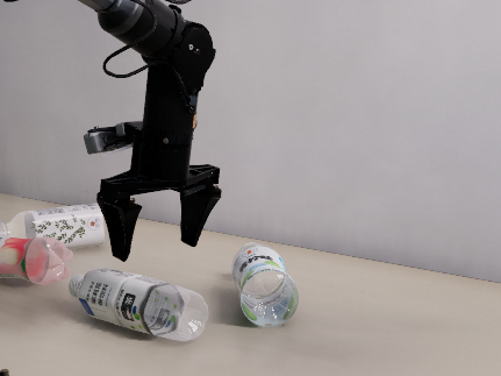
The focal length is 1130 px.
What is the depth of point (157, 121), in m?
1.215
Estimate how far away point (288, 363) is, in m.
1.215
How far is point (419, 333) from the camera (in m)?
1.312
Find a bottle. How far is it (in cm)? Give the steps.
Pixel: (165, 313)
Opposite edges: (134, 329), (149, 277)
Apparent size = √((149 - 134)² + (329 - 277)²) = 54 px
Actual size ≈ 6.3 cm
Distance = focal length × actual size / apparent size = 1130 × 6.3 / 54 = 131.8 cm
